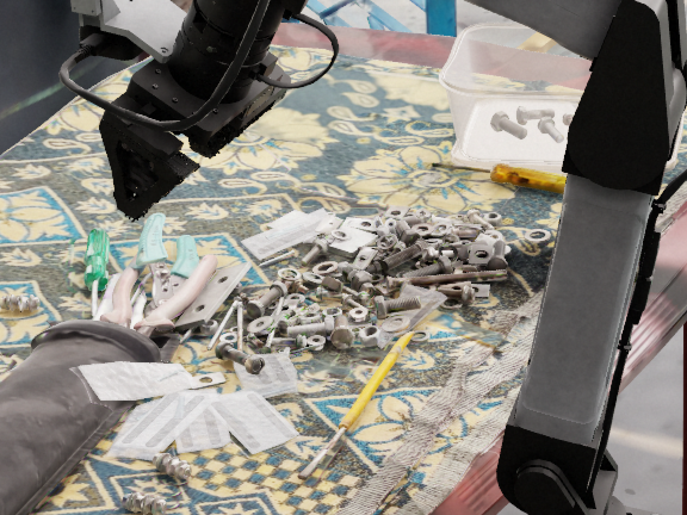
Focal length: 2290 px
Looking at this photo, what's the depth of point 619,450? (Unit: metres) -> Roughly 3.20 m.
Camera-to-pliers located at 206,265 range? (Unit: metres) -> Roughly 2.05 m.
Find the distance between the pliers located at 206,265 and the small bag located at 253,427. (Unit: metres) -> Roughly 0.27 m.
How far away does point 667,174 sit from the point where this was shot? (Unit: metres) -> Roughly 2.19 m.
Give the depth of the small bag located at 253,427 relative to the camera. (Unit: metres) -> Roughly 1.82 m.
